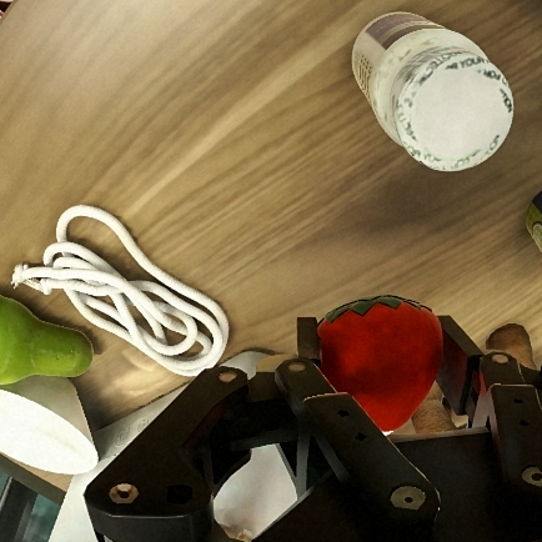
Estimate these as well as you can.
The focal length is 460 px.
1. Report the depth value at the surface at (309, 438). (in cm) Answer in JSON.
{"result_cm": 9.5}
2. Which is farther away in this picture, the surface at (276, 245) or the white oval dish at (49, 435)? Answer in JSON.
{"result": "white oval dish at (49, 435)"}
3. Distance of the surface at (386, 488) from the lens? (in cm) Answer in JSON.
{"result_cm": 6.9}
